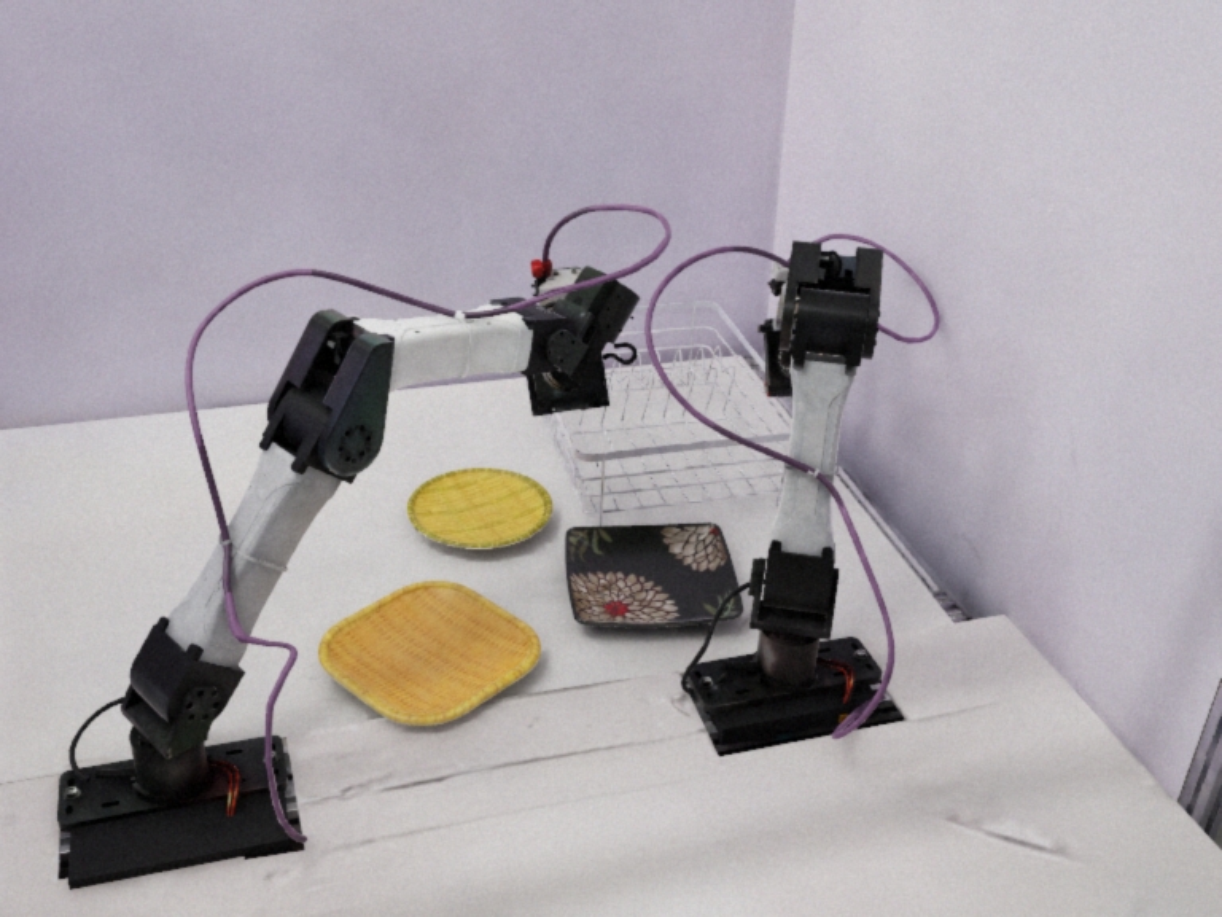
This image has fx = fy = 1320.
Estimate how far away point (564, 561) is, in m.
1.585
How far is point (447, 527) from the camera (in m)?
1.616
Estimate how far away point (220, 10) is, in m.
1.624
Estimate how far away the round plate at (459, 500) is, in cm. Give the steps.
Physical size ≈ 17.9 cm
Edge pixels: (407, 508), (552, 508)
Size in pixels = 552 - 407 = 145 px
Depth = focal length × physical size / size in pixels = 1320 × 17.9 / 145 = 163.0 cm
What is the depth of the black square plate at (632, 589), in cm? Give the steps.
Physical size ≈ 19.6 cm
Edge pixels: (566, 578), (734, 573)
Size in pixels = √((734 - 566)² + (578 - 573)²) = 168 px
Depth = focal length × physical size / size in pixels = 1320 × 19.6 / 168 = 154.0 cm
